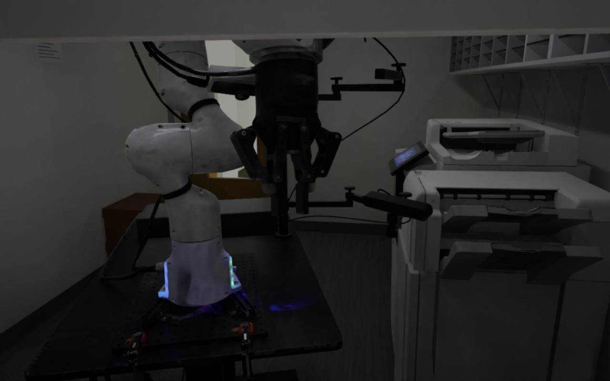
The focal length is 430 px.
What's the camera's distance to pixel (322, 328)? around 91.9 centimeters
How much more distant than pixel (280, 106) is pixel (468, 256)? around 62.7 centimeters
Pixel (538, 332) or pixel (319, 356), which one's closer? pixel (538, 332)
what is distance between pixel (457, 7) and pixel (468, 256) around 106.1 centimeters
